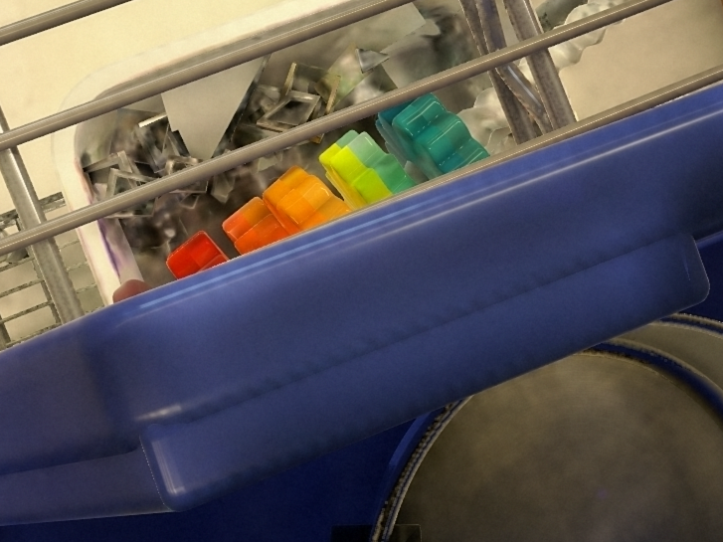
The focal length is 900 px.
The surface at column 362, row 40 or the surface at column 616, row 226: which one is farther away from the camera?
surface at column 362, row 40
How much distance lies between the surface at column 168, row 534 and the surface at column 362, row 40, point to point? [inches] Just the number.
21.0
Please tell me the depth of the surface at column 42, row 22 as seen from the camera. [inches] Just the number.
7.1
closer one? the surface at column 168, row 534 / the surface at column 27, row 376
surface at column 27, row 376
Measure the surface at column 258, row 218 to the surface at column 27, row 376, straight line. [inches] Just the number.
20.1
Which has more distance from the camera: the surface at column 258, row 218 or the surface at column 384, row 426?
surface at column 258, row 218
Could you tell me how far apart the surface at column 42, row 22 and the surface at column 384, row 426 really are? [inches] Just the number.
6.1
